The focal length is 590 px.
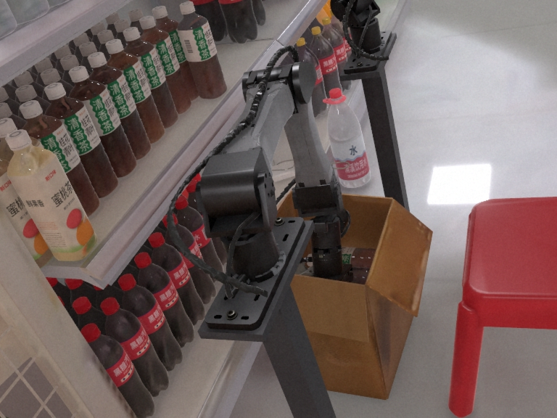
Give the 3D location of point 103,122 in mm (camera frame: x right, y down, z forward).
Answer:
(-301, -149, 1038)

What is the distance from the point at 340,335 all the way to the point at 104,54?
70.3cm

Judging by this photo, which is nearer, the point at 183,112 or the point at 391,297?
the point at 391,297

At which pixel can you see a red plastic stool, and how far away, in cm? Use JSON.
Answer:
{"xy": [510, 273], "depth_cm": 97.1}

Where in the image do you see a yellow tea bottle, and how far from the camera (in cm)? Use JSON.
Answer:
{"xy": [75, 241], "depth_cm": 88.9}

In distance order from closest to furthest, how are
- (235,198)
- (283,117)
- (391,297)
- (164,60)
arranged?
(235,198) < (283,117) < (391,297) < (164,60)

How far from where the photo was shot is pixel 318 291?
1.061 meters

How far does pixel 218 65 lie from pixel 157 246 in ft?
1.343

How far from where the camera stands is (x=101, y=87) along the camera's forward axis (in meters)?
1.030

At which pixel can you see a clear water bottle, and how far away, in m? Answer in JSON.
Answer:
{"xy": [337, 130], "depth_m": 1.718}

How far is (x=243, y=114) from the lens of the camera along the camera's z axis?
81.6cm

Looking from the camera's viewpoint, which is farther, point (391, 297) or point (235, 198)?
point (391, 297)

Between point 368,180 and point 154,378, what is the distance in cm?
94.9

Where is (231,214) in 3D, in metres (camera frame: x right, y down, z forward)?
(-0.055, 0.006, 0.707)

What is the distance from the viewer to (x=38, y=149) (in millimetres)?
839

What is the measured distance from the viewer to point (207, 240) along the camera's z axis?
135.3cm

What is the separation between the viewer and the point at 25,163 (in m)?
0.821

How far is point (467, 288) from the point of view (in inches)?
38.56

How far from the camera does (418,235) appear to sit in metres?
1.159

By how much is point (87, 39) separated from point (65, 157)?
0.355 metres
